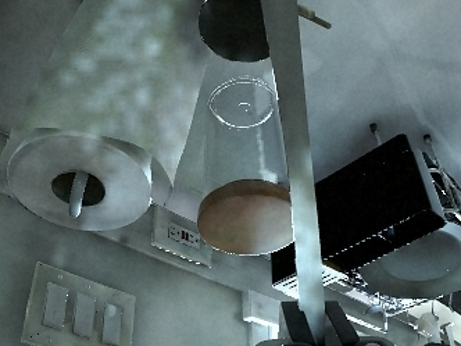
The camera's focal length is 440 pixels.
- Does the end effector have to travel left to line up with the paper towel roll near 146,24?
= Yep
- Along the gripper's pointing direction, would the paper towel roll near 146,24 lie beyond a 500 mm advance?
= Nope
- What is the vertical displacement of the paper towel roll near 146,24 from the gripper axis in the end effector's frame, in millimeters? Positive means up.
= 164
